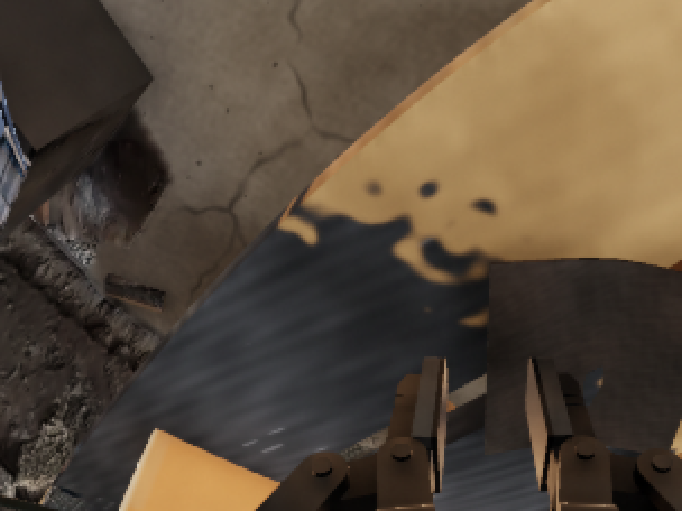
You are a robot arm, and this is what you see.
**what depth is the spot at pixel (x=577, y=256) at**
about 13.7 cm

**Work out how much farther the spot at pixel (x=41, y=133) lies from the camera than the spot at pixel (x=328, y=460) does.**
about 29.9 cm

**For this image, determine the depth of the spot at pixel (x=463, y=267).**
about 14.8 cm

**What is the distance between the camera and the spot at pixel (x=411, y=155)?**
about 13.2 cm

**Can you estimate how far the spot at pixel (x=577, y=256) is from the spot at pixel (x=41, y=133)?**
about 45.7 cm

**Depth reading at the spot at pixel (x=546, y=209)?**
about 13.1 cm

